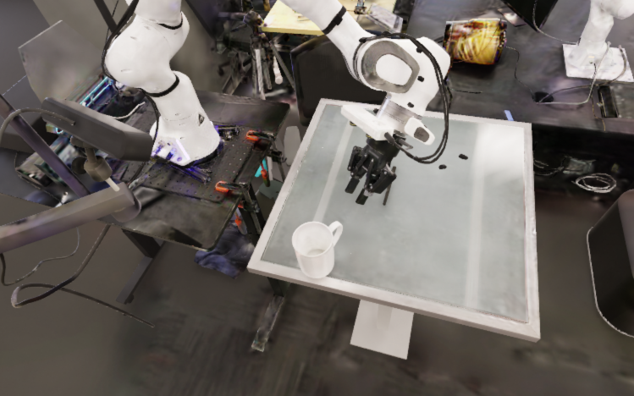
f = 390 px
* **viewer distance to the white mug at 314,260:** 32.5 inches
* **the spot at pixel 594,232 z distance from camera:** 78.4 inches
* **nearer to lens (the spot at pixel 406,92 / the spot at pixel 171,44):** The spot at pixel 406,92
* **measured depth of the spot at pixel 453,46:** 71.2 inches
